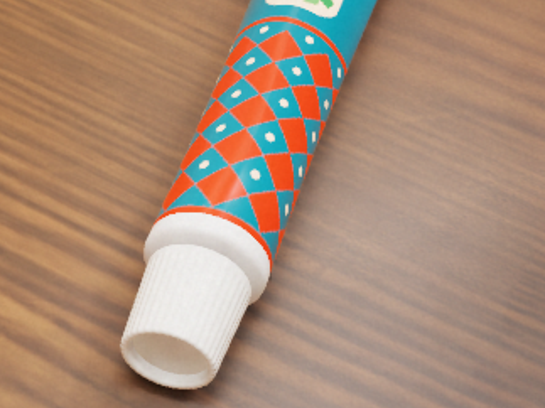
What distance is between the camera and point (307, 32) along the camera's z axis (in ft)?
0.651

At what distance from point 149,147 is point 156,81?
20 millimetres

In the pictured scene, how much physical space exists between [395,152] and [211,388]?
0.226 feet

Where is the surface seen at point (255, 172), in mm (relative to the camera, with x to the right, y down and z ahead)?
(-3, -5, 171)

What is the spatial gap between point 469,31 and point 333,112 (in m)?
0.047

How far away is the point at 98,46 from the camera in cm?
22.0

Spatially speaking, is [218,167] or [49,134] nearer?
[218,167]

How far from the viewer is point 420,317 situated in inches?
7.06

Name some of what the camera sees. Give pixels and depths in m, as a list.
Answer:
- toothpaste cap [171,322]: 0.151 m

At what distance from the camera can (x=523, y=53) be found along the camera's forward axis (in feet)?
0.767

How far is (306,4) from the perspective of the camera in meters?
0.203

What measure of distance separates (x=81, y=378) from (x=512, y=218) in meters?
0.090

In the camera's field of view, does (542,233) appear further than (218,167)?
Yes

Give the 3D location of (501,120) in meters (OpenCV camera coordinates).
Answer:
(0.051, -0.019, 0.217)

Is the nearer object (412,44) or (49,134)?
(49,134)

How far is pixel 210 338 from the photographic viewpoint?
0.153m

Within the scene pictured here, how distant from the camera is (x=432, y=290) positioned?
18.4 cm

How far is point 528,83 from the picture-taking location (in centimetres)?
22.6
